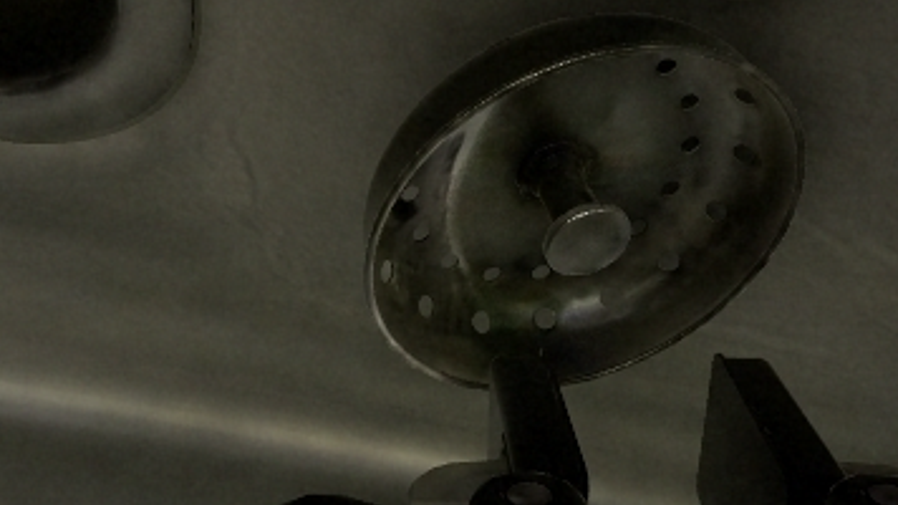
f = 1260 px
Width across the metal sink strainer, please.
79 millimetres
